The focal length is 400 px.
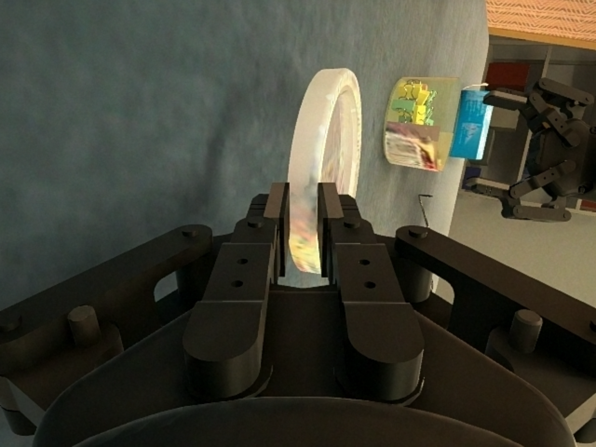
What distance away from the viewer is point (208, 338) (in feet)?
0.21

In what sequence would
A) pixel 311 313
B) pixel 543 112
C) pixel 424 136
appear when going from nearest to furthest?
pixel 311 313, pixel 424 136, pixel 543 112

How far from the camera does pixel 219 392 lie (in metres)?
0.06

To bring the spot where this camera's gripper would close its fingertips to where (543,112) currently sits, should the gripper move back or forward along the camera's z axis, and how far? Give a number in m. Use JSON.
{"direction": "forward", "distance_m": 0.258}

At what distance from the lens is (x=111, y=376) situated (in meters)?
0.07

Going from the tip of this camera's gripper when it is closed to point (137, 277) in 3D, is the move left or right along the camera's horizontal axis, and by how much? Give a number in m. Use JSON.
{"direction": "left", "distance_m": 0.040}

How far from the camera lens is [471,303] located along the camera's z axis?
0.10m

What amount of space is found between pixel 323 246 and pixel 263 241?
28 millimetres

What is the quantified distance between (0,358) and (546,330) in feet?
0.34

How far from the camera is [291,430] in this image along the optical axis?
29mm

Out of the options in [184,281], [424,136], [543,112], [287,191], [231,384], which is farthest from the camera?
[543,112]

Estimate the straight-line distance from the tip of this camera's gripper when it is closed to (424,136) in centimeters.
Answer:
26.0

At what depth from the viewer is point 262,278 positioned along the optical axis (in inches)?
3.31

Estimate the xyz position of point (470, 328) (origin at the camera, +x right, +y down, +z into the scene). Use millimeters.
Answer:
(42, 25, 97)

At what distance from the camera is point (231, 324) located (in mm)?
67

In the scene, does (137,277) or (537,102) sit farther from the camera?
(537,102)

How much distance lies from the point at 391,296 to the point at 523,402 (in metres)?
0.03

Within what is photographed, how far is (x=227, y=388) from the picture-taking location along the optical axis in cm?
6.2

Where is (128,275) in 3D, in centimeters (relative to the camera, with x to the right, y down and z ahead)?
(-4.0, 1.2, 9.5)

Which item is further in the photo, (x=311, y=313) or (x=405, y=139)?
(x=405, y=139)

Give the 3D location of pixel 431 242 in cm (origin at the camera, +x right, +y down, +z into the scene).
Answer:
(3.6, 0.5, 10.9)

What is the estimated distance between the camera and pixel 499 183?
1.355ft

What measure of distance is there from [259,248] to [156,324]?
1.36 inches

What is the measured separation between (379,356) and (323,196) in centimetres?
8.8

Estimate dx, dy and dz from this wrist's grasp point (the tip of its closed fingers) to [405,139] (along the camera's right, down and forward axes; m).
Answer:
(0.101, -0.077, 0.230)

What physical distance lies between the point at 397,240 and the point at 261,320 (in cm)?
5.6
